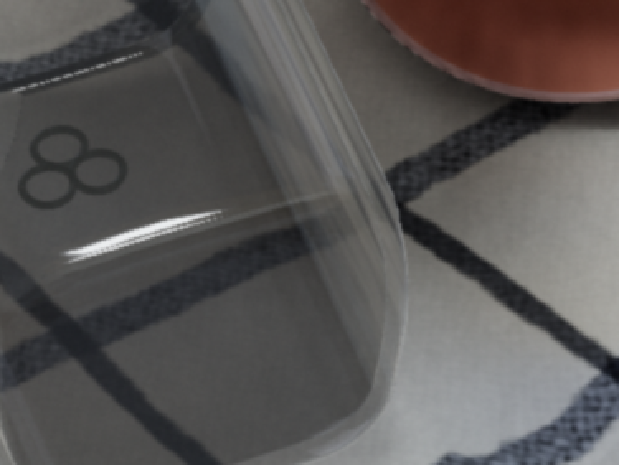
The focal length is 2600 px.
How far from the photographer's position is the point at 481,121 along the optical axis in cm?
41.7

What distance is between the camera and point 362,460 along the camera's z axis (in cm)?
36.5

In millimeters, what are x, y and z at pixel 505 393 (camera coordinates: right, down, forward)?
(28, 23, 374)

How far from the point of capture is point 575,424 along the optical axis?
36.9 cm

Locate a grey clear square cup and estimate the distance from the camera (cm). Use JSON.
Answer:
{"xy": [55, 215], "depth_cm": 31.8}

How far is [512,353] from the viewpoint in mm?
379

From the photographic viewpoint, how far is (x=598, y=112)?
41.7 centimetres

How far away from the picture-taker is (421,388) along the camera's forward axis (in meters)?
0.374

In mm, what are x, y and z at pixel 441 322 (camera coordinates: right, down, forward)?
(19, 13, 384)

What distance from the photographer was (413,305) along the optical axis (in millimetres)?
387

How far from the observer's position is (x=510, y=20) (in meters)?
0.422
